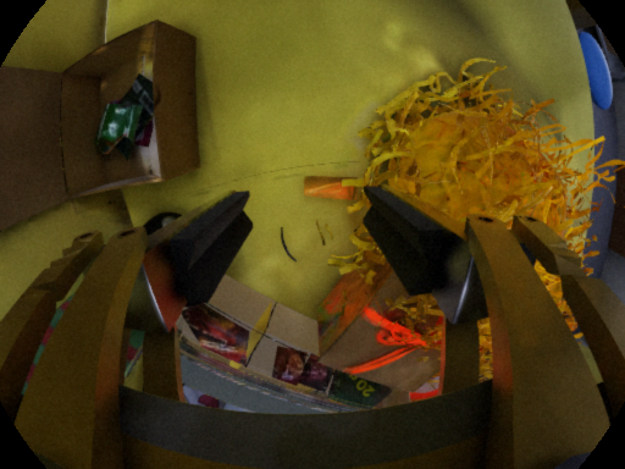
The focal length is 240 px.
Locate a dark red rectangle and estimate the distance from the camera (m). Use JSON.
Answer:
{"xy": [287, 365], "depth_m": 0.173}

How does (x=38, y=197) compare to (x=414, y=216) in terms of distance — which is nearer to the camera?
(x=414, y=216)

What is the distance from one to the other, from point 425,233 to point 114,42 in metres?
0.21

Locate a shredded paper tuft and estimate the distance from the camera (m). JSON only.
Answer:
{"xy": [401, 299], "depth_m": 0.122}

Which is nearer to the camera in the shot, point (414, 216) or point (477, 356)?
point (477, 356)

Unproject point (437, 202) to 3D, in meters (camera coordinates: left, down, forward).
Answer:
(-0.071, -0.018, 0.125)

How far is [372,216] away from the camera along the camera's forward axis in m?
0.12

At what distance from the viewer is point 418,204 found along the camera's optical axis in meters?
0.08

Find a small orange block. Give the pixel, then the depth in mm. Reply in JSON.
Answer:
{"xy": [328, 186], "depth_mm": 173}

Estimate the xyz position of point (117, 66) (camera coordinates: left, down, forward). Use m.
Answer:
(0.169, -0.146, 0.127)

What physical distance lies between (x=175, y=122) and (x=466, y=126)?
7.29 inches

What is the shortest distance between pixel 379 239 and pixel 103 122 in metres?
0.23

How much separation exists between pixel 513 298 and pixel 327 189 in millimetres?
159

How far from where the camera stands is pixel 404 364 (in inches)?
6.48

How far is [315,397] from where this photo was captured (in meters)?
0.14

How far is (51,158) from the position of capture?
10.0cm

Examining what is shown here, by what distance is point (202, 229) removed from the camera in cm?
6.5

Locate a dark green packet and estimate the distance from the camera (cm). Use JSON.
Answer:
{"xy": [140, 95], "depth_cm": 13.4}

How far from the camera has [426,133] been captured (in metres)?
0.13

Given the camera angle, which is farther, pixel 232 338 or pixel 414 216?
pixel 232 338

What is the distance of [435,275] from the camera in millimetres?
63
